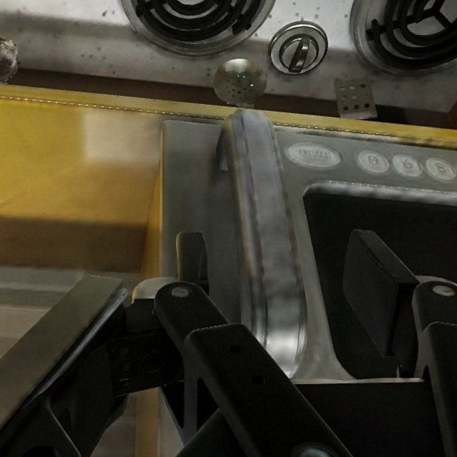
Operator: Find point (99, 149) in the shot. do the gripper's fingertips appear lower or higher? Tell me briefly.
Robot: In the shot, the gripper's fingertips appear lower than point (99, 149).
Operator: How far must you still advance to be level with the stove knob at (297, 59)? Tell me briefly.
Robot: The stove knob at (297, 59) is 0.352 metres ahead.
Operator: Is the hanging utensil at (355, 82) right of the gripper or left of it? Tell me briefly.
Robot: The answer is right.
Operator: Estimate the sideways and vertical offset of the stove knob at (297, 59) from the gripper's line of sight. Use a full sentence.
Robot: Move 0.081 metres to the right and 0.023 metres up to align with the stove knob at (297, 59).
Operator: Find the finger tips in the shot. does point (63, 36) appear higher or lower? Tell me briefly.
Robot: In the shot, point (63, 36) appears higher than the finger tips.
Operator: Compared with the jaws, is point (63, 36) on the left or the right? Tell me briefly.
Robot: Should be left.
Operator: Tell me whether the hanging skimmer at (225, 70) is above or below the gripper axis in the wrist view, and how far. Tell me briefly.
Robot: It's 0.019 metres up.
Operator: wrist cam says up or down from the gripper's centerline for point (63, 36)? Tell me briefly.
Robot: Up, in the camera frame.
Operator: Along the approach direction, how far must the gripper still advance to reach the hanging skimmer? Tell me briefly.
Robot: Estimated 0.310 metres.
